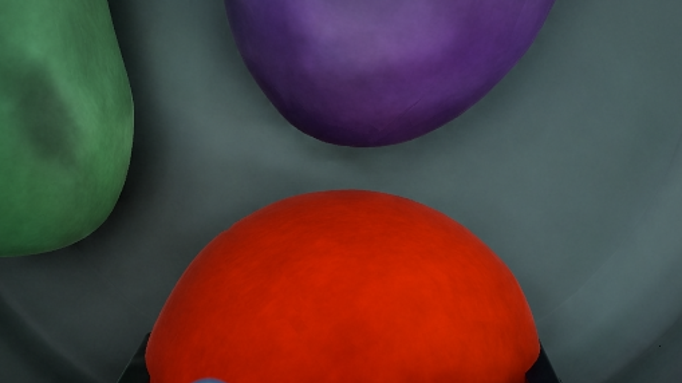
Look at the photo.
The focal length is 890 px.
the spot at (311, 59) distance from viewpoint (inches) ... 6.4
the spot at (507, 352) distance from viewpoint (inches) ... 6.3
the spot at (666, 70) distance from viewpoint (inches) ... 8.6
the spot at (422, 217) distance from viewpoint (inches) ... 6.6
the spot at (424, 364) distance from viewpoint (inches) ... 5.8
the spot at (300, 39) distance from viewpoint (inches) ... 6.4
